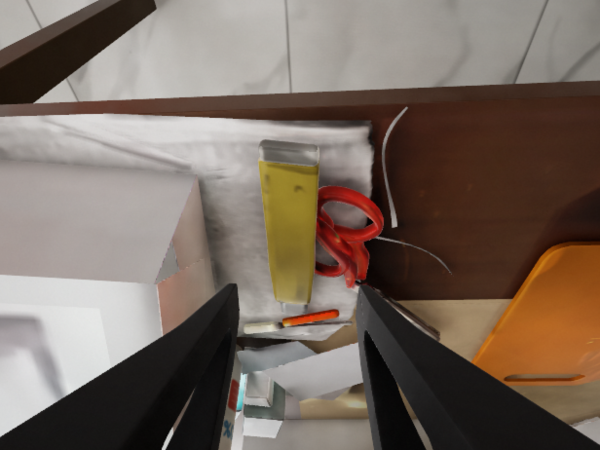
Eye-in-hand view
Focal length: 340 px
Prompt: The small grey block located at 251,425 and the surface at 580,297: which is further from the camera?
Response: The small grey block located at 251,425

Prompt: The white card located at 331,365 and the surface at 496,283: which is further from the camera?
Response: The white card located at 331,365

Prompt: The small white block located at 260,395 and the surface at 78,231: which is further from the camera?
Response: The small white block located at 260,395

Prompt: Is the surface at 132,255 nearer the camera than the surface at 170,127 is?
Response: Yes

